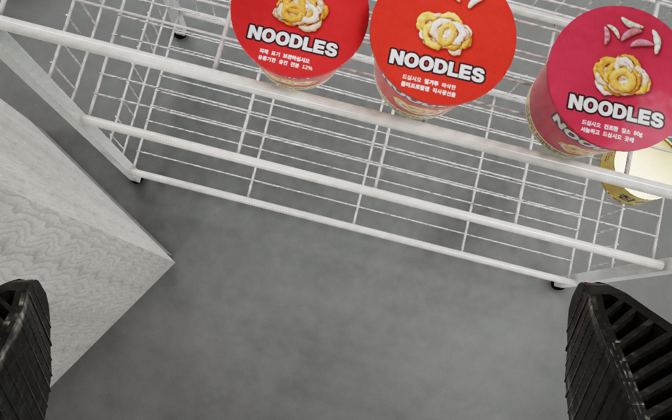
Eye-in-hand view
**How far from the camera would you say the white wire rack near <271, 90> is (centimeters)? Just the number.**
51.4

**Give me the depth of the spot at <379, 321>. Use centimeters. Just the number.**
109.3

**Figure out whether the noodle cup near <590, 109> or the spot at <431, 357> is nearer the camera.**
noodle cup near <590, 109>

